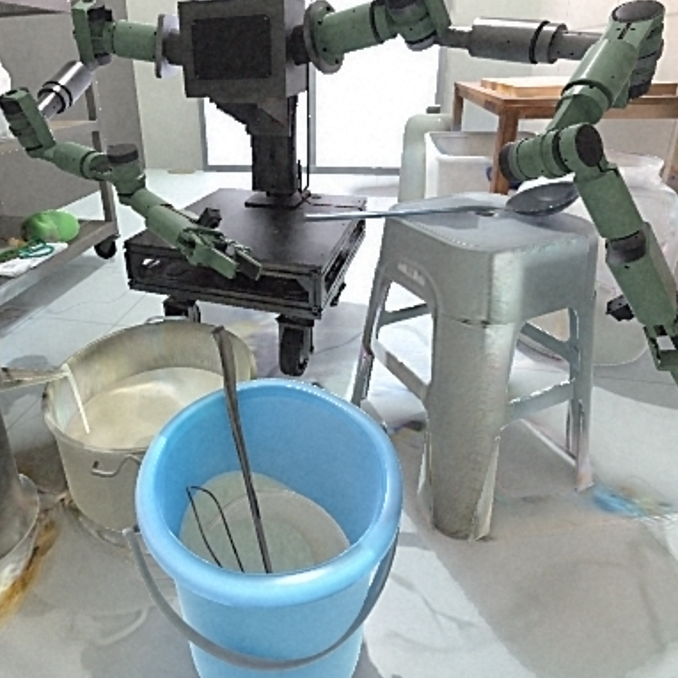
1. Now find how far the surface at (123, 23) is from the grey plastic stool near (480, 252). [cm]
101.7
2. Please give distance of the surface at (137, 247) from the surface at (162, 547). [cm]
78.7
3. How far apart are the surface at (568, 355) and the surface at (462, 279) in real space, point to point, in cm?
38.7
